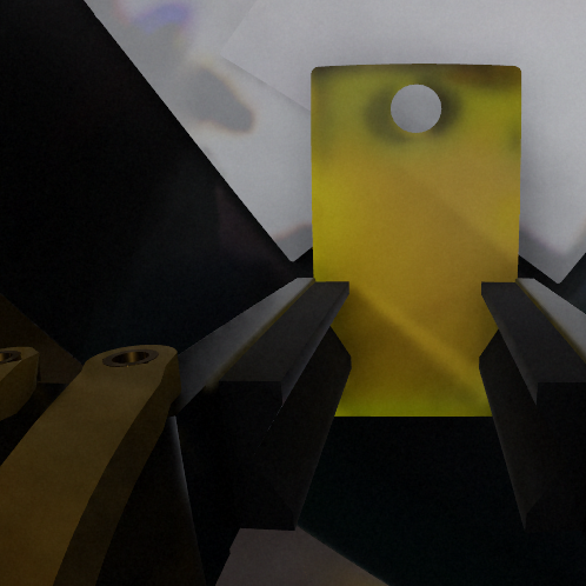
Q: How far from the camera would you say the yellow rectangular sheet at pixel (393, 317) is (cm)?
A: 13.3 centimetres
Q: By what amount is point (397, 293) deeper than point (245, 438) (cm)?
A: 6.1 centimetres
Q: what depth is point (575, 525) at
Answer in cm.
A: 6.4 centimetres
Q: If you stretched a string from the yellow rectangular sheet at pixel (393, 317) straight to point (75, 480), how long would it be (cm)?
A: 10.4 centimetres
